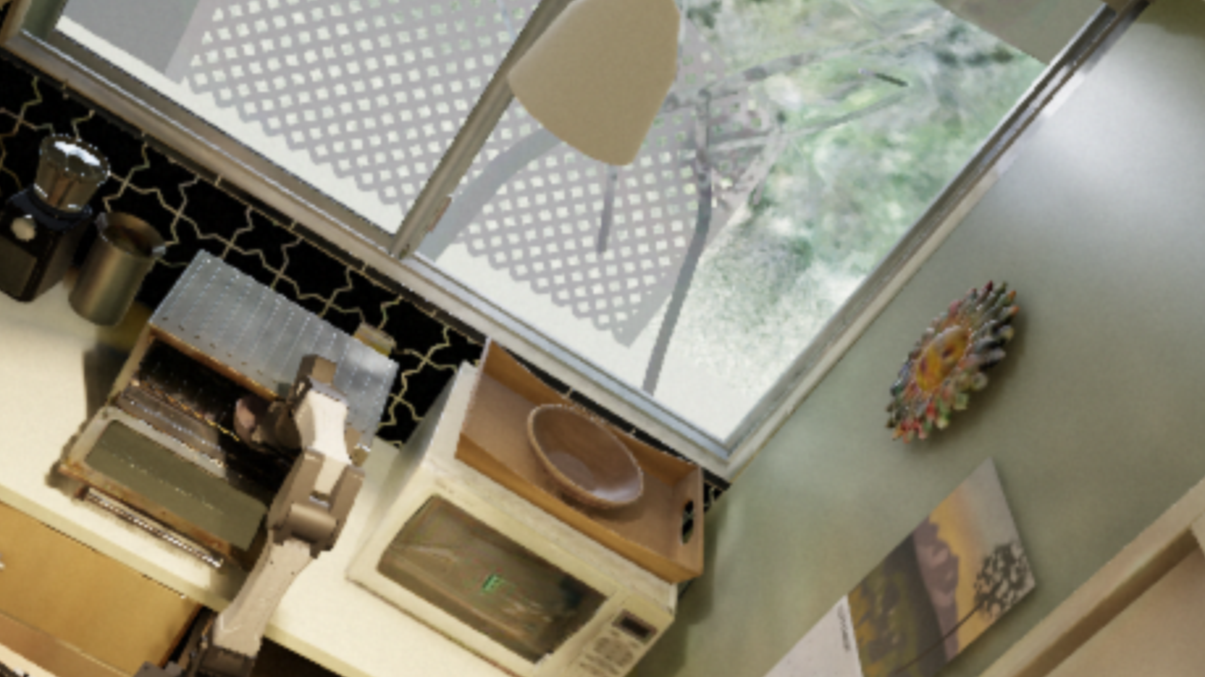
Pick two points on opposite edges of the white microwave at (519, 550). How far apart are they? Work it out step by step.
Real size ~ 58.9 cm
Edge pixels: (393, 461), (653, 645)
Size in the image = sqrt((653 - 393)**2 + (645 - 461)**2) = 319 px
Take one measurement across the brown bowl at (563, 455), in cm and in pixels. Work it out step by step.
Real size ~ 25.0 cm
Edge pixels: (534, 409), (630, 505)
Size in the image = sqrt((630 - 534)**2 + (505 - 409)**2) = 136 px
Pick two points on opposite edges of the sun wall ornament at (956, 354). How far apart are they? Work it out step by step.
Real size ~ 28.3 cm
Edge pixels: (892, 432), (1010, 291)
Size in the image = sqrt((1010 - 892)**2 + (432 - 291)**2) = 184 px
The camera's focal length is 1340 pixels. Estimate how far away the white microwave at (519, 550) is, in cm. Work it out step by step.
Depth = focal length * real size / size in the image = 1340 * 58.9 / 319 = 247.4 cm
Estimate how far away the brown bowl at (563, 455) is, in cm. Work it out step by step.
Depth = focal length * real size / size in the image = 1340 * 25.0 / 136 = 246.3 cm
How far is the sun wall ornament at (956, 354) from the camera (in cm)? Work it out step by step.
Depth = focal length * real size / size in the image = 1340 * 28.3 / 184 = 206.1 cm
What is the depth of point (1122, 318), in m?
1.808
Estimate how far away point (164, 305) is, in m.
2.223
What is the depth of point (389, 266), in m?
2.599
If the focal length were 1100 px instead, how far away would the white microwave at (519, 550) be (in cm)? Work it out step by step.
Depth = focal length * real size / size in the image = 1100 * 58.9 / 319 = 203.1 cm
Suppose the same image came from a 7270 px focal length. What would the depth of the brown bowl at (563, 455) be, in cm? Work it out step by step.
Depth = focal length * real size / size in the image = 7270 * 25.0 / 136 = 1336.4 cm
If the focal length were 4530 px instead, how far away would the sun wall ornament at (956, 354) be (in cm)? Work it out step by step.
Depth = focal length * real size / size in the image = 4530 * 28.3 / 184 = 696.7 cm
